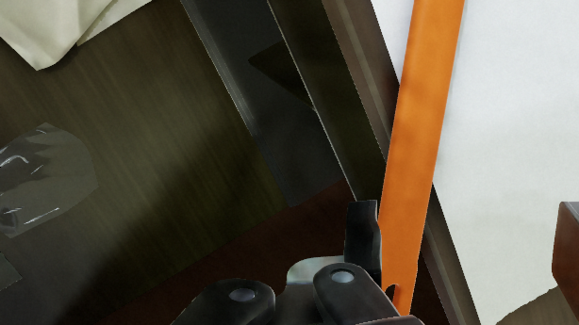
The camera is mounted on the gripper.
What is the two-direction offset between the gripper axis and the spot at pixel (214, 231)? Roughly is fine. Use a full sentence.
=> The sideways and vertical offset from the gripper's axis to the spot at pixel (214, 231) is 14cm left and 15cm down.
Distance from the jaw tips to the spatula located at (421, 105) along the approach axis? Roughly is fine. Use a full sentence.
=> The fingertips would draw even with the spatula located at (421, 105) after a forward move of 7cm.
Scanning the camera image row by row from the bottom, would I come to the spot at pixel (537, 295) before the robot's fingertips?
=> Yes.
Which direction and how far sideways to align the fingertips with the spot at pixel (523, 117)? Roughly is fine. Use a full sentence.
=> Seen from the wrist camera, the spot at pixel (523, 117) is offset from the fingertips by 4cm right.
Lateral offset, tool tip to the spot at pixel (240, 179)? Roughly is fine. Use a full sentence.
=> The lateral move that lines the hand up with the spot at pixel (240, 179) is 12cm left.
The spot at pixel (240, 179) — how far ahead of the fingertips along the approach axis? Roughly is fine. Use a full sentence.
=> The axial distance from the jaws to the spot at pixel (240, 179) is 32cm.
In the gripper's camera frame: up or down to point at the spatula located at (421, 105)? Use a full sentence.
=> Judging by the wrist camera, the tool tip reaches alignment with the spatula located at (421, 105) by moving up.
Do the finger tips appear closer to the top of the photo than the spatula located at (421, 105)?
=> No.
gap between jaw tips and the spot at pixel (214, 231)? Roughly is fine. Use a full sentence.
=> The spot at pixel (214, 231) is located 37cm from the end effector's fingertips.
